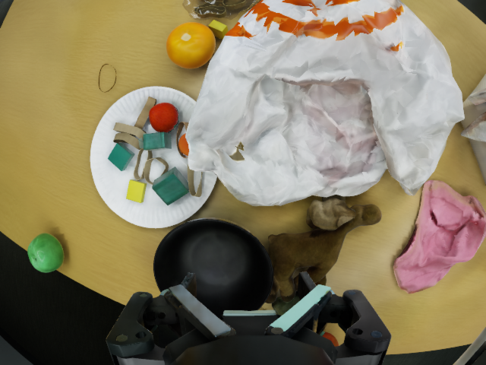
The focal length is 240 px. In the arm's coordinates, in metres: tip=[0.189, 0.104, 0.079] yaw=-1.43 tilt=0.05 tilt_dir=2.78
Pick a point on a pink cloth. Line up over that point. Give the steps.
Pink cloth: pixel (421, 261)
Spot straight below the gripper: (248, 233)
Gap right in the image ~ 0.323 m
Gap up in the image ~ -0.074 m
Image right, in the arm's axes = (cos(yaw), sin(yaw)) = (cos(-1.43), sin(-1.43)) = (0.140, -0.990)
Image up, in the arm's axes = (-sin(yaw), cos(yaw)) = (0.990, 0.140)
Move = gap right * image right + gap up * image up = 0.323 * (0.140, -0.990) + (-0.074) * (0.990, 0.140) = (-0.028, -0.330) m
Goal = tip + move = (0.189, 0.104) + (-0.028, -0.330) = (0.161, -0.226) m
Distance to move = sqrt((-0.028)**2 + (-0.330)**2) = 0.331 m
Already lined up (within 0.02 m)? 0.331 >= 0.02, so no
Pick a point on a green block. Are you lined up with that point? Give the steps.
Green block: pixel (168, 184)
Spot straight below the gripper: (248, 233)
Gap right in the image ~ -0.113 m
Gap up in the image ~ 0.070 m
Image right, in the arm's axes = (cos(yaw), sin(yaw)) = (cos(-1.43), sin(-1.43)) = (0.140, -0.990)
Image up, in the arm's axes = (-sin(yaw), cos(yaw)) = (0.990, 0.140)
Move = gap right * image right + gap up * image up = -0.113 * (0.140, -0.990) + 0.070 * (0.990, 0.140) = (0.053, 0.122) m
Goal = tip + move = (0.189, 0.104) + (0.053, 0.122) = (0.242, 0.226) m
Distance to move = sqrt(0.053**2 + 0.122**2) = 0.133 m
Lined up (within 0.02 m)? 0.133 >= 0.02, so no
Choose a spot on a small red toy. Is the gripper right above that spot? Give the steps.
Small red toy: pixel (168, 118)
Spot straight below the gripper: (248, 233)
Gap right in the image ~ -0.113 m
Gap up in the image ~ 0.164 m
Image right, in the arm's axes = (cos(yaw), sin(yaw)) = (cos(-1.43), sin(-1.43)) = (0.140, -0.990)
Image up, in the arm's axes = (-sin(yaw), cos(yaw)) = (0.990, 0.140)
Move = gap right * image right + gap up * image up = -0.113 * (0.140, -0.990) + 0.164 * (0.990, 0.140) = (0.147, 0.135) m
Goal = tip + move = (0.189, 0.104) + (0.147, 0.135) = (0.336, 0.239) m
Distance to move = sqrt(0.147**2 + 0.135**2) = 0.200 m
Lined up (within 0.02 m)? 0.200 >= 0.02, so no
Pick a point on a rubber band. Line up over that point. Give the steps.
Rubber band: pixel (146, 176)
Spot straight below the gripper: (248, 233)
Gap right in the image ~ -0.161 m
Gap up in the image ~ 0.079 m
Image right, in the arm's axes = (cos(yaw), sin(yaw)) = (cos(-1.43), sin(-1.43)) = (0.140, -0.990)
Image up, in the arm's axes = (-sin(yaw), cos(yaw)) = (0.990, 0.140)
Move = gap right * image right + gap up * image up = -0.161 * (0.140, -0.990) + 0.079 * (0.990, 0.140) = (0.056, 0.170) m
Goal = tip + move = (0.189, 0.104) + (0.056, 0.170) = (0.245, 0.274) m
Distance to move = sqrt(0.056**2 + 0.170**2) = 0.179 m
Already lined up (within 0.02 m)? 0.179 >= 0.02, so no
